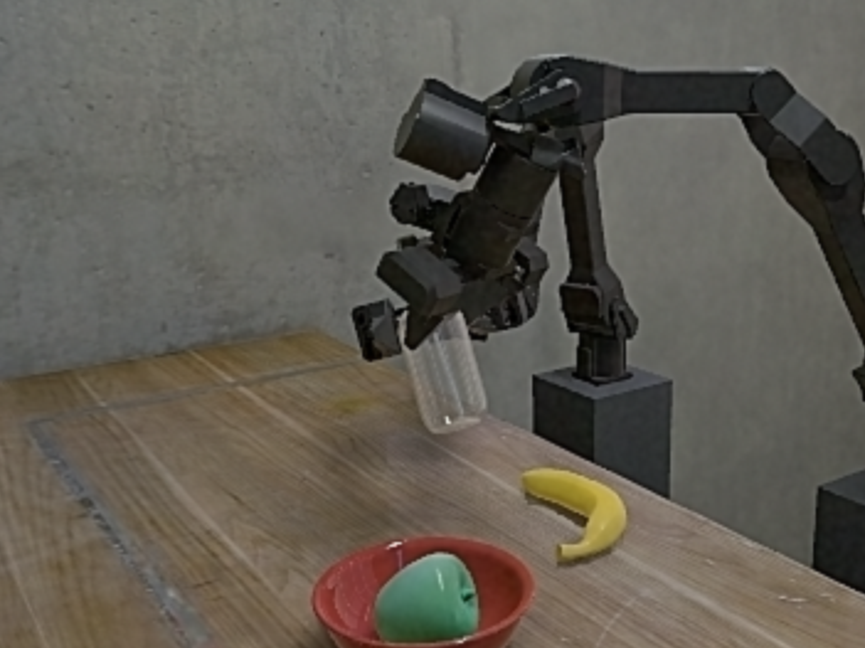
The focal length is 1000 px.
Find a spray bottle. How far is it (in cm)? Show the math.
Position in the image: (444, 385)
Endpoints: (409, 377), (475, 358)
Apparent span = √((475 − 409)² + (377 − 358)²) = 69 px
Real span ≈ 6.1 cm
Distance from the camera = focal length × real span ÷ apparent span = 1000 × 6.1 ÷ 69 = 88.4 cm
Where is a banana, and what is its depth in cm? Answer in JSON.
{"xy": [565, 484], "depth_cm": 97.2}
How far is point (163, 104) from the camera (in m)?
1.496
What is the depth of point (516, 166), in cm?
79.4
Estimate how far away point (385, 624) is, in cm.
71.3
